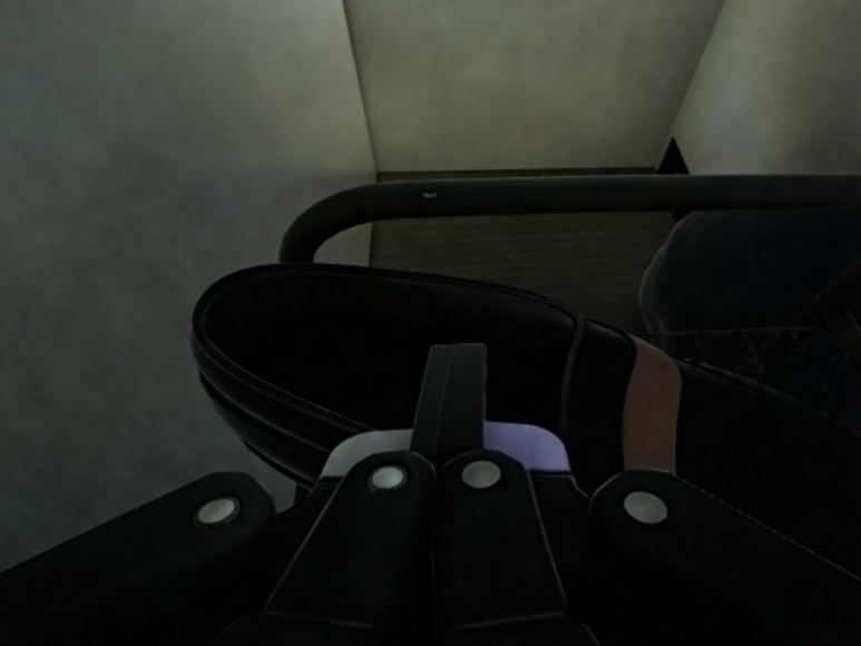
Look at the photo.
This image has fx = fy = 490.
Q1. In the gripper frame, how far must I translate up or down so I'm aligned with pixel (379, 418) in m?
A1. 0.060 m down.

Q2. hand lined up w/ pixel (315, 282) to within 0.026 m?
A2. No.

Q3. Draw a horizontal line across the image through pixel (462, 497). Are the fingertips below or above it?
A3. Above.

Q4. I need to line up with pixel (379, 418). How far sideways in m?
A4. 0.040 m to the left.

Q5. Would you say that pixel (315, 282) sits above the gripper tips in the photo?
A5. Yes.

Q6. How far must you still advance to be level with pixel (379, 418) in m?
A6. 0.082 m.

